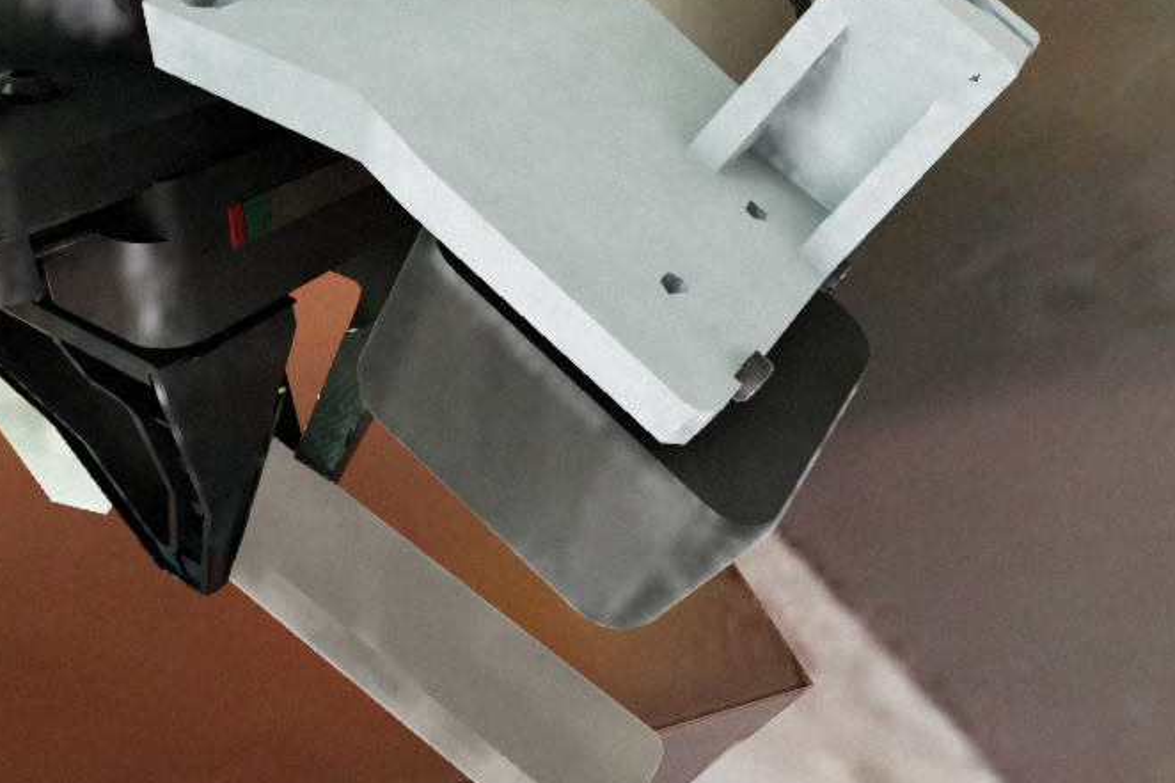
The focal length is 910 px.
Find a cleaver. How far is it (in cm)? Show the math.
Position in the image: (574, 735)
Edges: (389, 711), (479, 596)
Size in pixels = sqrt((479 - 389)**2 + (711 - 596)**2) = 146 px
Physical size ~ 2.5 cm
Depth = focal length * physical size / size in pixels = 910 * 2.5 / 146 = 15.6 cm
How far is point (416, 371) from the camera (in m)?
0.09
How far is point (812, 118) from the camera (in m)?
0.10
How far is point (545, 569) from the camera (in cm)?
8.9
